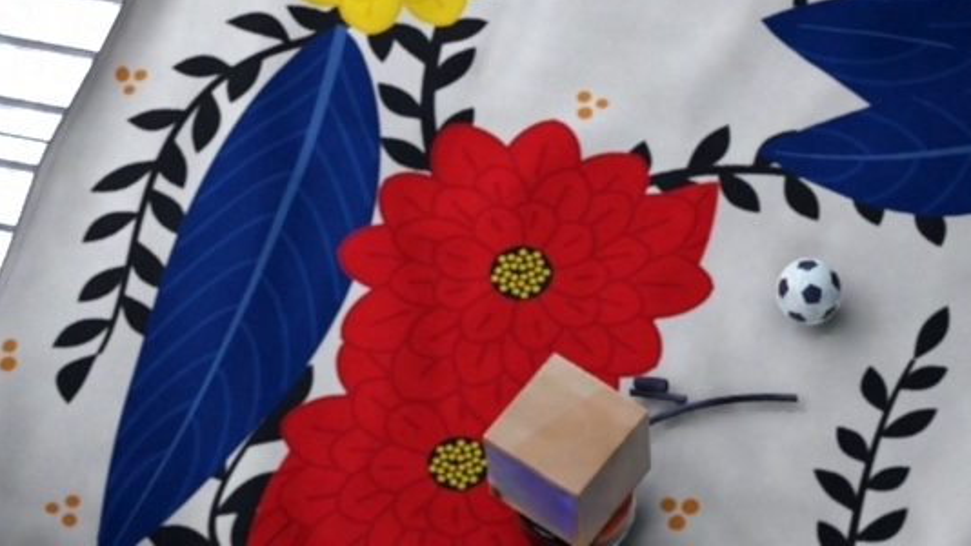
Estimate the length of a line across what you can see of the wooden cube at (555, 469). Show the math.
Actual span: about 8.1 cm
Edge pixels: (526, 516), (609, 386)
Span in the image = sqrt((609 - 526)^2 + (516 - 386)^2) = 154 px
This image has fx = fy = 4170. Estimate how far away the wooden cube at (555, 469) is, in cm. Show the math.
Distance from the camera = focal length * actual span / span in the image = 4170 * 8.1 / 154 = 219.3 cm
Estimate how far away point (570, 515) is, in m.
2.07
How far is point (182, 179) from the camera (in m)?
2.26
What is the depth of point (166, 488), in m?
2.15
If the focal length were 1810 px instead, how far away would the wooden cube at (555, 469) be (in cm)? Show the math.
Distance from the camera = focal length * actual span / span in the image = 1810 * 8.1 / 154 = 95.2 cm
